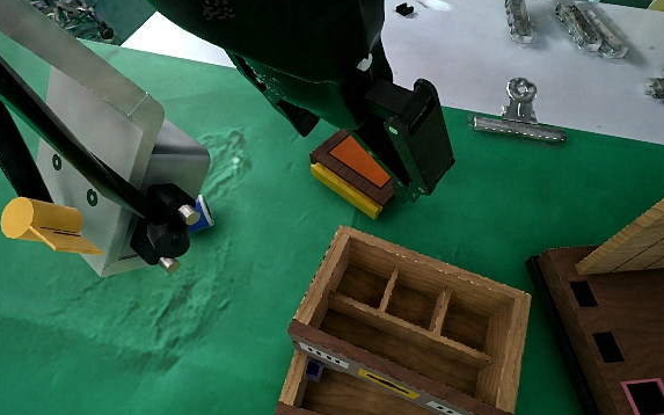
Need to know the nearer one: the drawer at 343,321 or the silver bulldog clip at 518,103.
drawer
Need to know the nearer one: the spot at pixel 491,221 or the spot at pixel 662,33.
spot at pixel 491,221
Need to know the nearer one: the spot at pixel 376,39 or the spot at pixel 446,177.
spot at pixel 376,39
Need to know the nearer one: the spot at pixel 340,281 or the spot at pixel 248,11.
spot at pixel 248,11
